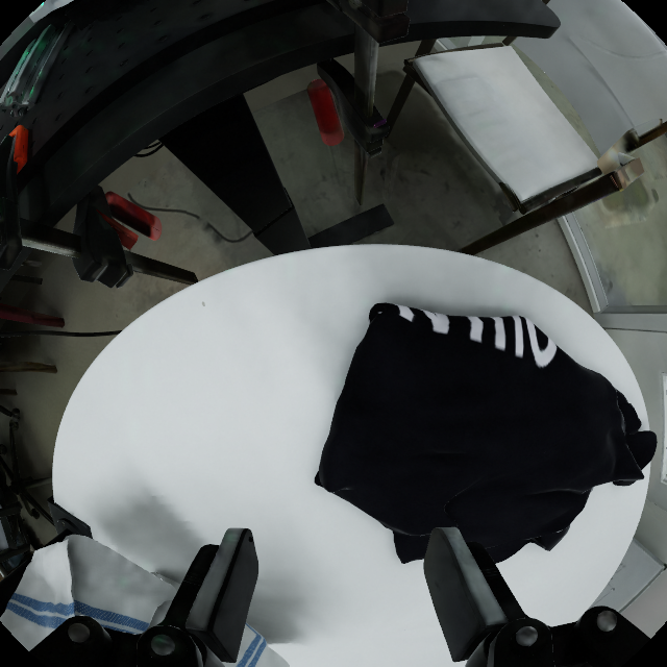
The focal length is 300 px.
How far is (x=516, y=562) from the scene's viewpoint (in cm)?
23.4

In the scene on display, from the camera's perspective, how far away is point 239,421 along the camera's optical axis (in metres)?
0.228

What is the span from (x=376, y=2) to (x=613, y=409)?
346mm

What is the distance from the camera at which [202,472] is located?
0.231m

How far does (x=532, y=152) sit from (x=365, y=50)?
0.654 m

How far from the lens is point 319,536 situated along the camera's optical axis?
233 millimetres

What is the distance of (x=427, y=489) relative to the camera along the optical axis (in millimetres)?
207

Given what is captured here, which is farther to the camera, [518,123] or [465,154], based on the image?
[465,154]

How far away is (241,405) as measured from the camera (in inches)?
8.96

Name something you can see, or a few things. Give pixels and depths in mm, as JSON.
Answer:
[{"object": "black shirt", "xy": [492, 460], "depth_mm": 201}]

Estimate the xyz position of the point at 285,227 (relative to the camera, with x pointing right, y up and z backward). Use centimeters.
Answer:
(-8.9, 19.5, -53.3)

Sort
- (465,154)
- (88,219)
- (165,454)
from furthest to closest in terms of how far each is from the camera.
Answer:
(465,154), (165,454), (88,219)

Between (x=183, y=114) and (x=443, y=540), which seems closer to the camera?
(x=443, y=540)

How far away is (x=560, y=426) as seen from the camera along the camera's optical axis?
0.192 m

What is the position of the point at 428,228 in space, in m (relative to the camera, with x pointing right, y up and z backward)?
(0.307, 0.337, -0.905)

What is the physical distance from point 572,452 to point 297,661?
45.0cm

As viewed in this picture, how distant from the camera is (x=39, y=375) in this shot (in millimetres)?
949

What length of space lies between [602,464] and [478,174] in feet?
3.341
